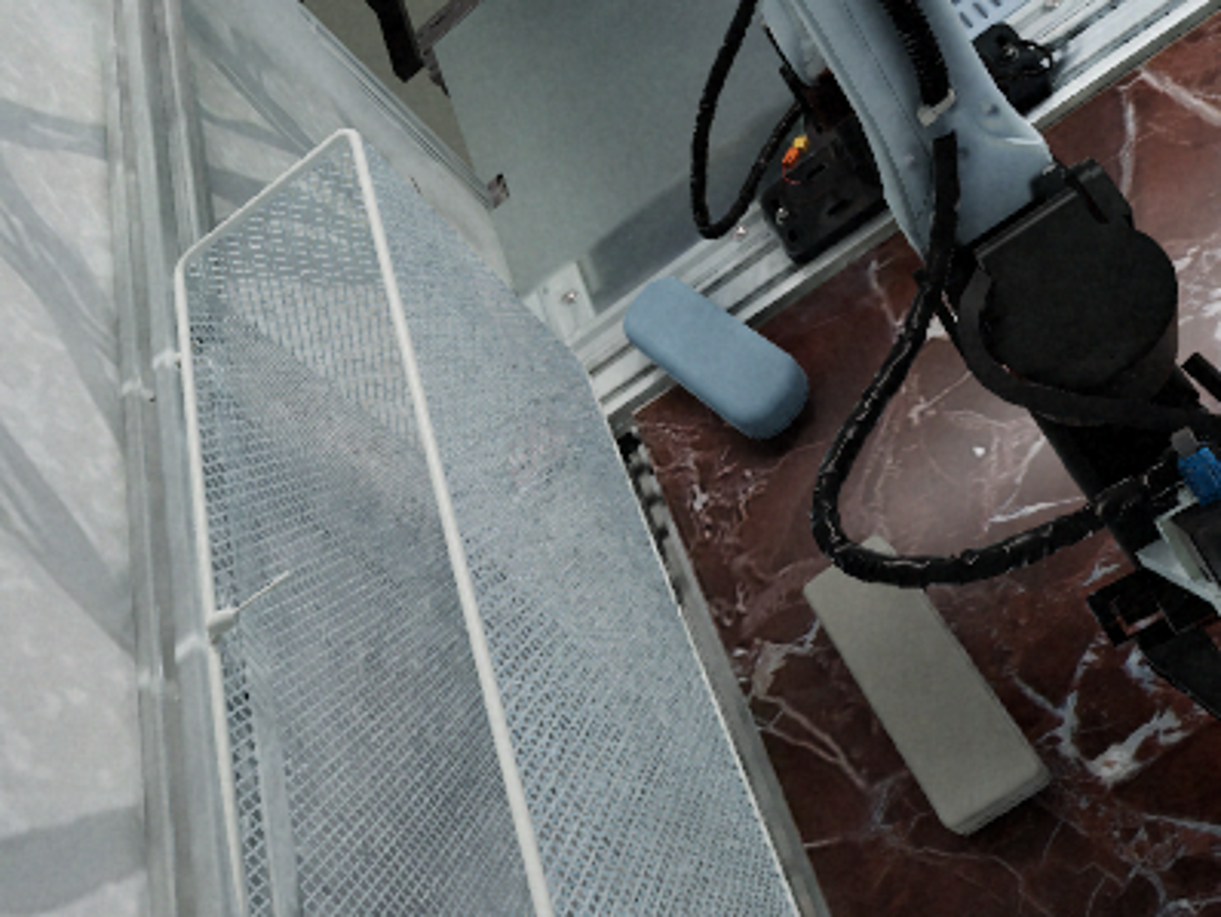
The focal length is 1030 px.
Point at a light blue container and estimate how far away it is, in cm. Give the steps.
Location: (762, 406)
Endpoints: (690, 389), (742, 322)
Apparent size = √((742 − 690)² + (389 − 322)²) = 85 px
Actual size ≈ 5.7 cm
Distance from the camera = focal length × actual size / apparent size = 1030 × 5.7 / 85 = 69.1 cm
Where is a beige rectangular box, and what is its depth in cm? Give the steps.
Location: (977, 771)
Endpoints: (877, 715), (969, 657)
Apparent size = √((969 − 877)² + (715 − 657)²) = 109 px
Actual size ≈ 5.8 cm
Distance from the camera = focal length × actual size / apparent size = 1030 × 5.8 / 109 = 54.8 cm
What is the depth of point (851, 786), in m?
0.594
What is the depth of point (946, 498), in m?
0.622
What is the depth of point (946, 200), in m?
0.402
